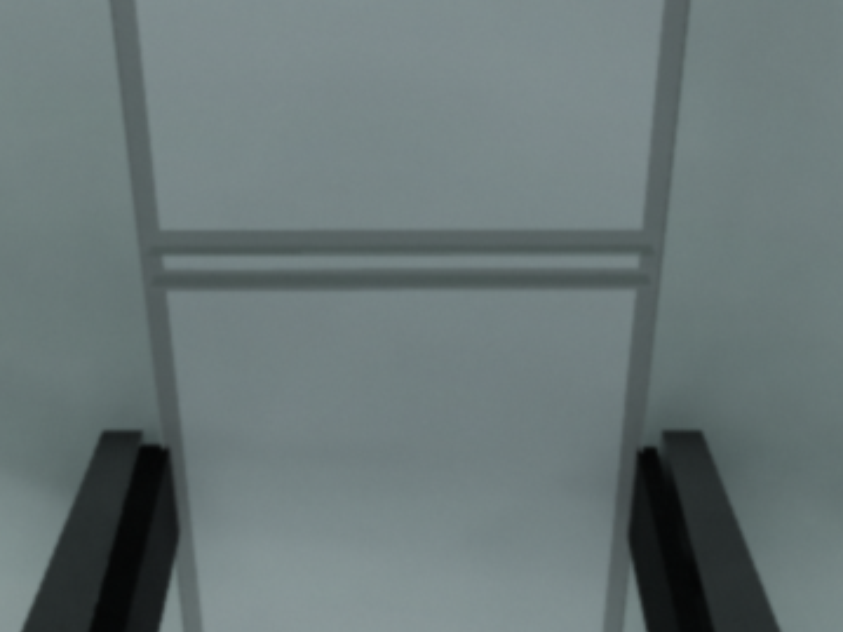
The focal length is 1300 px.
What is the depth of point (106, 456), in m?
0.13
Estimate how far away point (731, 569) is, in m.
0.12
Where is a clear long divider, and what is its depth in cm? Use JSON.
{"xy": [393, 36], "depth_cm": 10.9}
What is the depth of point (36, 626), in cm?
11.0
